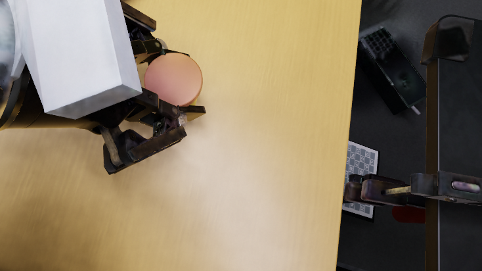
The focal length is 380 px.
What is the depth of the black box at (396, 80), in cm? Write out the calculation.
Physical size ≈ 27.9 cm
Opposite edges: (366, 36), (420, 114)
Apparent size = √((420 - 366)² + (114 - 36)²) = 95 px
Distance = focal length · physical size / apparent size = 380 · 27.9 / 95 = 111.6 cm
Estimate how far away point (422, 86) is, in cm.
112.3
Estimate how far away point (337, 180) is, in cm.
36.7
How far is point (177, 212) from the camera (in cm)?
35.2
